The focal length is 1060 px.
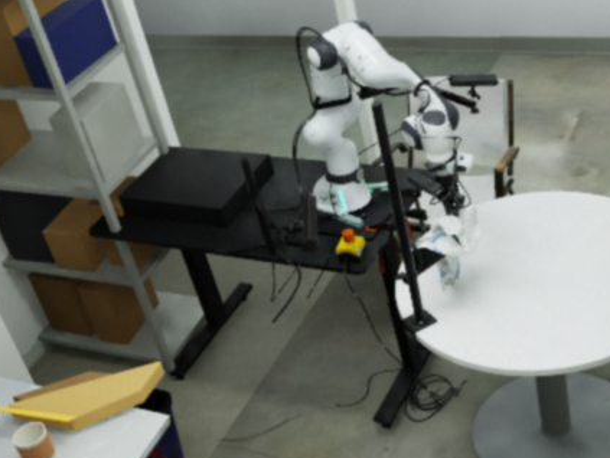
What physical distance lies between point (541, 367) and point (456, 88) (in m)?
1.64

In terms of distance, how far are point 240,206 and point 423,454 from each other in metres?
1.11

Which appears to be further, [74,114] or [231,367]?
[231,367]

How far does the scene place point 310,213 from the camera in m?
3.17

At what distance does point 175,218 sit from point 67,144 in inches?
19.23

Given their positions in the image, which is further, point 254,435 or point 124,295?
point 124,295

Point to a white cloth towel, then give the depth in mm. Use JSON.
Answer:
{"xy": [443, 241], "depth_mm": 3168}

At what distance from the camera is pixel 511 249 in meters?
3.49

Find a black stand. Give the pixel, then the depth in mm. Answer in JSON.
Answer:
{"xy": [420, 321], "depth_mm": 3277}

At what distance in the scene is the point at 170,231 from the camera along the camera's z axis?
3903 mm

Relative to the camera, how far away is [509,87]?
4.28 metres

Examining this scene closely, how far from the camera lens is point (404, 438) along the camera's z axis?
152.95 inches

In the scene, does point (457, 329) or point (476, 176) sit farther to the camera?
point (476, 176)

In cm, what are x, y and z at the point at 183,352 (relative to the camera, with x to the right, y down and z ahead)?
(-52.0, 53.0, 456.2)

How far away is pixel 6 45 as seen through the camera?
3.73m

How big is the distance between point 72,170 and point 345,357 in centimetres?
131.7

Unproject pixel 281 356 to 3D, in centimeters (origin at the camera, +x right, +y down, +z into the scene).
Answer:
(-9.6, 52.8, 440.5)

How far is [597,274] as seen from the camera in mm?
3300

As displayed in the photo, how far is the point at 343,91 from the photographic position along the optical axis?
3.44 m

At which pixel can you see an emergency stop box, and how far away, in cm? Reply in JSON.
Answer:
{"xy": [346, 251], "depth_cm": 346.8}
